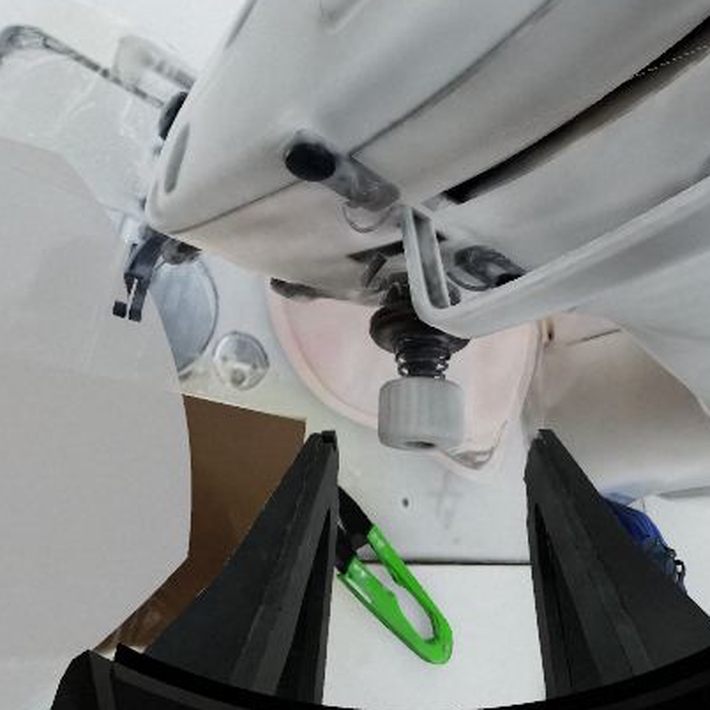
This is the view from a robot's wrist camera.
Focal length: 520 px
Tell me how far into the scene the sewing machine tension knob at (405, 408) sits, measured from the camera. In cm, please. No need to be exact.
11 cm

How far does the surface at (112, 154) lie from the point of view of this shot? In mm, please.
215 mm

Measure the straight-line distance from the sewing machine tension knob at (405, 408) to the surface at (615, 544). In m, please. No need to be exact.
0.05 m

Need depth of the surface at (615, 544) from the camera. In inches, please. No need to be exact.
3 in

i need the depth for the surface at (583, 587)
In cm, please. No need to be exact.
7 cm

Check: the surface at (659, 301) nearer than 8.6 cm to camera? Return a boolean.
false

